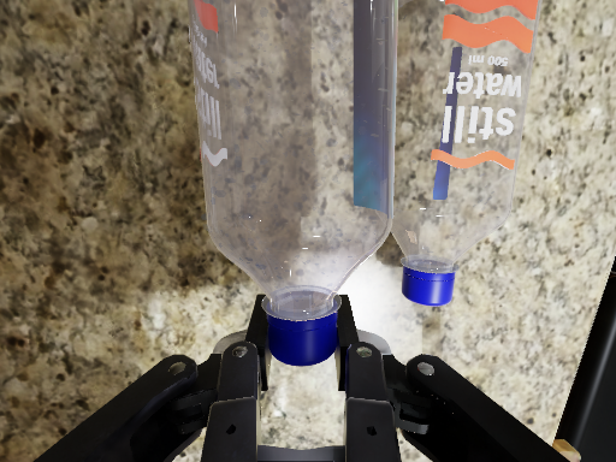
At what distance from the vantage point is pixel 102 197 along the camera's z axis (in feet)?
0.585

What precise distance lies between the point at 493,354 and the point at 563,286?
0.074 meters

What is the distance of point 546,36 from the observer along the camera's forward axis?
0.188 meters

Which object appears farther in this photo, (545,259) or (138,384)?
(545,259)

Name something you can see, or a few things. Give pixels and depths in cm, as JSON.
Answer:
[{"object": "water bottle", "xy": [280, 135], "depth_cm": 7.8}]

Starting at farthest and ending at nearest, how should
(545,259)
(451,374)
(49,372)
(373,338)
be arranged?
1. (545,259)
2. (49,372)
3. (373,338)
4. (451,374)

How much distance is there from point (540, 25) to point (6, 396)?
0.423 m

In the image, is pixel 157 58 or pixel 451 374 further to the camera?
pixel 157 58

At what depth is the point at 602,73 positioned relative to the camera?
0.197 m

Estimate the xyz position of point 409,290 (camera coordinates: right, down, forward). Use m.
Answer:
(0.060, 0.035, 0.173)

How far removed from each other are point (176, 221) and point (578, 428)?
113.4cm

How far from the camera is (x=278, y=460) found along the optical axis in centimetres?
6.9

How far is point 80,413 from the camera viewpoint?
205 mm

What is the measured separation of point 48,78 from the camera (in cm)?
16.3

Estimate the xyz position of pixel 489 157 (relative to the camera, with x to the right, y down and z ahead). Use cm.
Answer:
(8.2, -3.4, 13.4)

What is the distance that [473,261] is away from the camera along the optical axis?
0.704 feet

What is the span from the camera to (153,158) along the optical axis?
0.177 meters

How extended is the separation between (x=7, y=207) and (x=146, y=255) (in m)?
0.081
